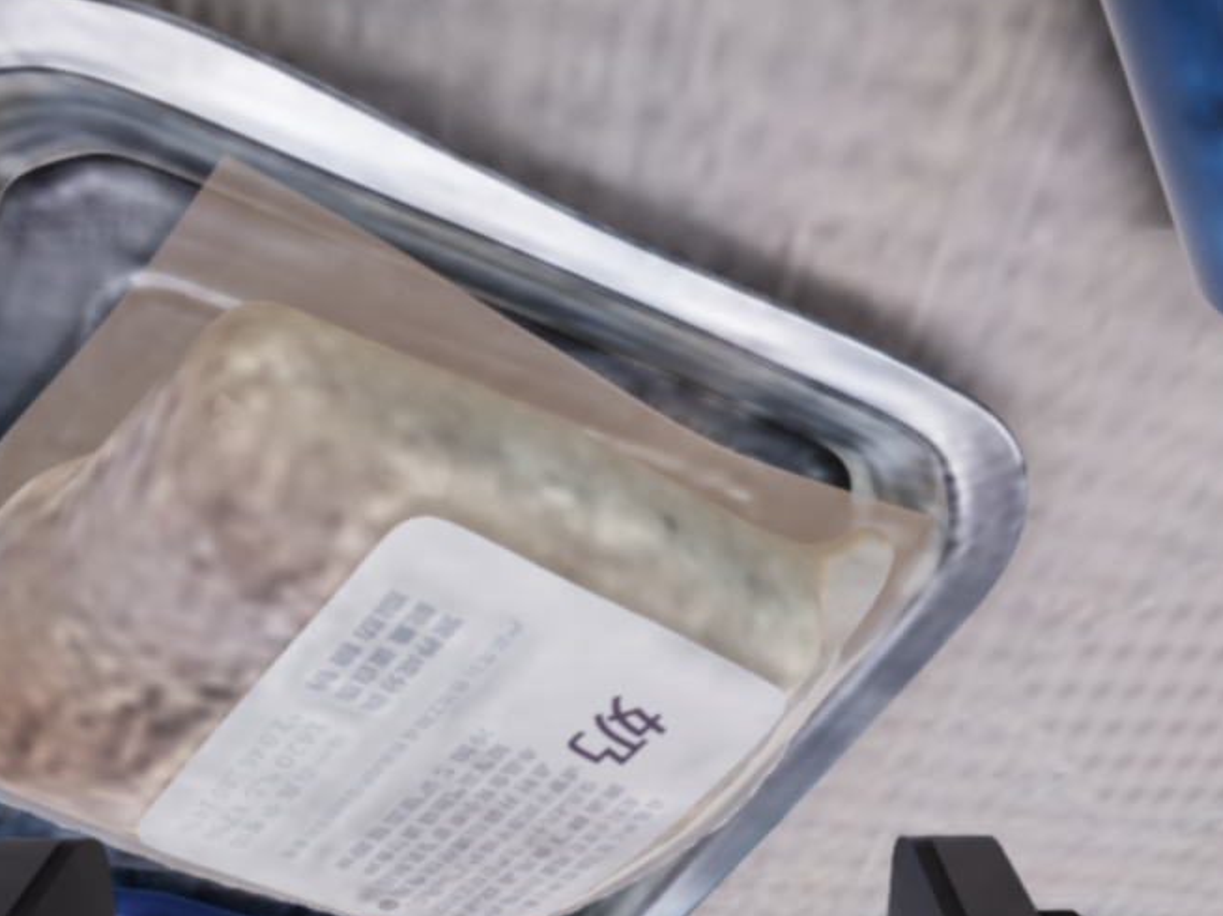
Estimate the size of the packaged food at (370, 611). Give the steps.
True size ≈ 12.5 cm
Edge pixels: (11, 427), (746, 805)
Size in the image = √((746 − 11)² + (805 − 427)²) = 827 px
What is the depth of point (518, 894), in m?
0.17
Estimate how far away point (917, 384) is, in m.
0.17
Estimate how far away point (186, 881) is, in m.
0.23
